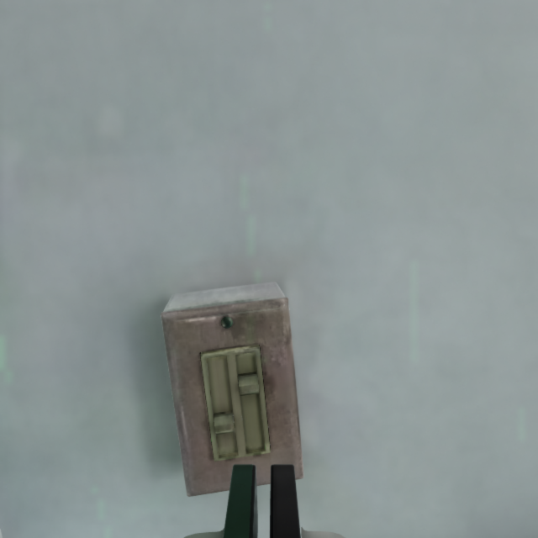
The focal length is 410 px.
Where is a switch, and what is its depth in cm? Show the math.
Location: (208, 325)
Edges: (172, 396), (295, 379)
Apparent size = √((295 - 172)² + (396 - 379)²) = 124 px
Physical size ≈ 7.0 cm
Distance = focal length × physical size / apparent size = 410 × 7.0 / 124 = 23.1 cm
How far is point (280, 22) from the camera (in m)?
0.25
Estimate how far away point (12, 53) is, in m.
0.23
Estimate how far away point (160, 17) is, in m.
0.24
